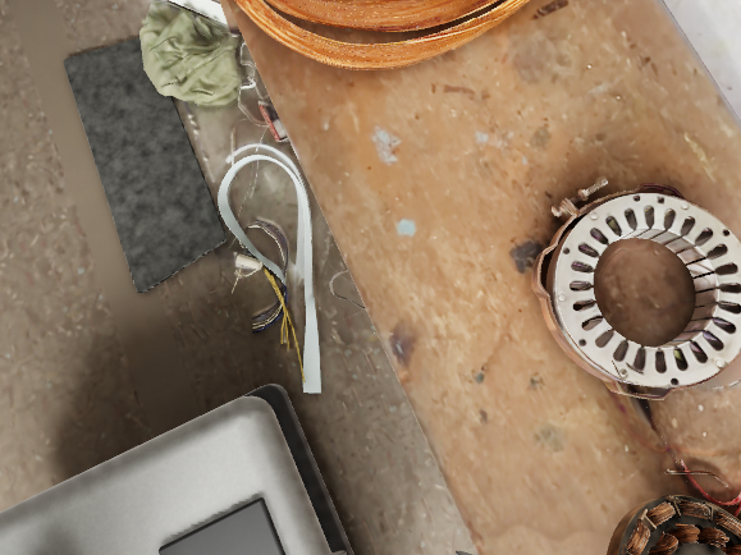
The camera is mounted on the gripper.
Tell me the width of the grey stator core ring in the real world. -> 147 mm.
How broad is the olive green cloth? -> 211 mm.
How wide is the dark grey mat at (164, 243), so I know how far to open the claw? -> 190 mm.
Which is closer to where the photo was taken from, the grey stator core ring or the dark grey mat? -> The grey stator core ring.
